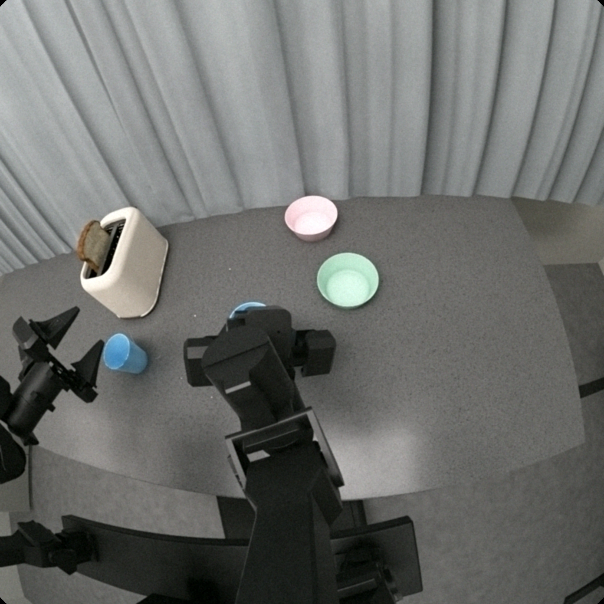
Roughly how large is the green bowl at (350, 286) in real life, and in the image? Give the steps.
Real size ≈ 11.1 cm
Edge pixels: (327, 299), (368, 259)
Size in pixels = sqrt((368 - 327)^2 + (299 - 259)^2) = 57 px
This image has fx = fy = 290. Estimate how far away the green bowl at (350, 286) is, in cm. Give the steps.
Distance from the camera = focal length * real size / size in pixels = 290 * 11.1 / 57 = 56.5 cm
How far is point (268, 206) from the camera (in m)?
0.707
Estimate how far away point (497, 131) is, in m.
0.490
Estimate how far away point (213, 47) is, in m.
0.380
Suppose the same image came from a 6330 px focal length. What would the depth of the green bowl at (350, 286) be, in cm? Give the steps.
Distance from the camera = focal length * real size / size in pixels = 6330 * 11.1 / 57 = 1232.7 cm
